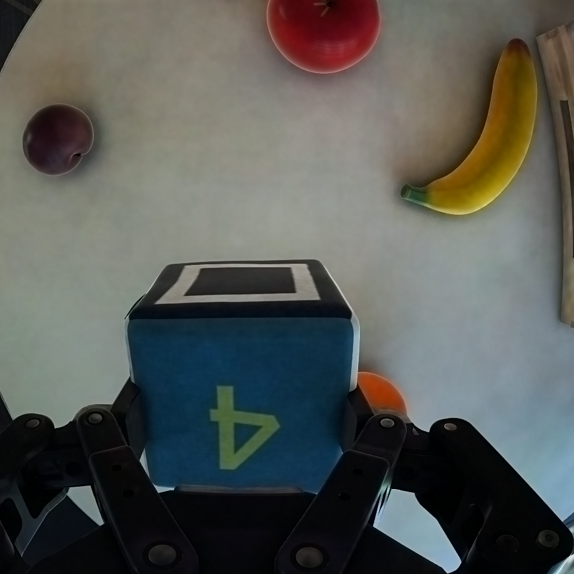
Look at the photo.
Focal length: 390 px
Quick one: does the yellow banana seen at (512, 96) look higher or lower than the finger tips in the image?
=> higher
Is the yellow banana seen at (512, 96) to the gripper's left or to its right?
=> right
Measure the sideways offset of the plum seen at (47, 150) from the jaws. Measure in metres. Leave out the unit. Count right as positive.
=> -0.133
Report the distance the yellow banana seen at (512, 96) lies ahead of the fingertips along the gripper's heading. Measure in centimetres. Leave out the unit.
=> 11.2
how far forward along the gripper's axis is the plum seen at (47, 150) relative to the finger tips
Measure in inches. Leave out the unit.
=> 3.9
